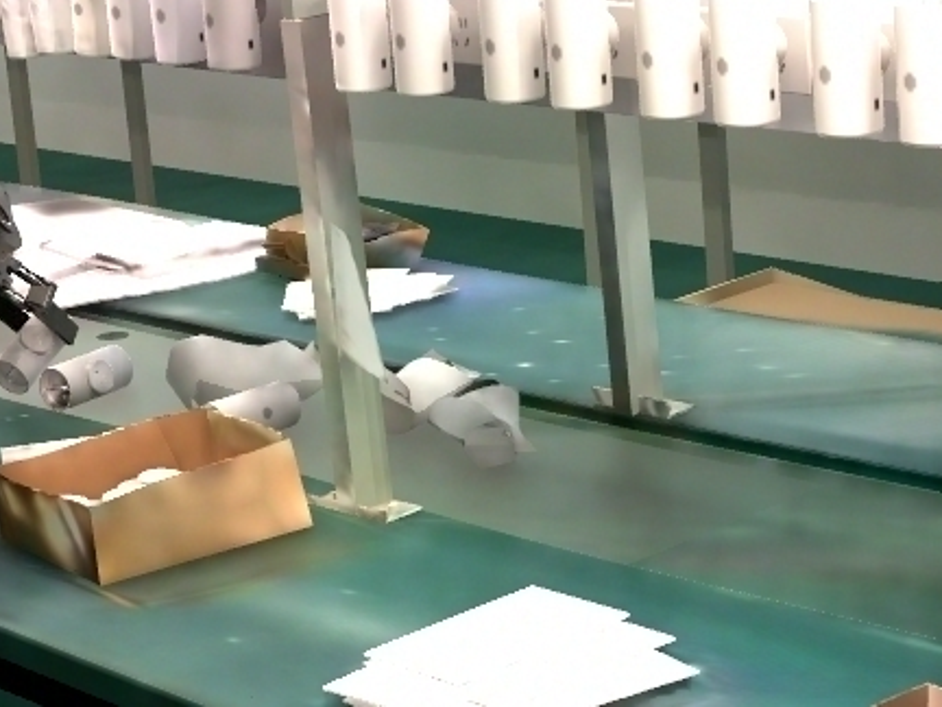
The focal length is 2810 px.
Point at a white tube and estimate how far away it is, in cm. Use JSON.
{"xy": [25, 369], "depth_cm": 281.4}
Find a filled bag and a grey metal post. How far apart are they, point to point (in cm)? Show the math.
Filled bag: pixel (476, 426), depth ~ 246.5 cm
Grey metal post: pixel (360, 435), depth ~ 234.9 cm
Gap across the image ~ 10.1 cm
Depth gap = 246.5 - 234.9 = 11.6 cm
Straight-line distance = sqrt(gap across the image**2 + depth gap**2) = sqrt(10.1**2 + 11.6**2) = 15.4 cm
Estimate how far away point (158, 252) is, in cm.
329.3
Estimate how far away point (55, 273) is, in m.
3.280
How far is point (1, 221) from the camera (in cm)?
229.9
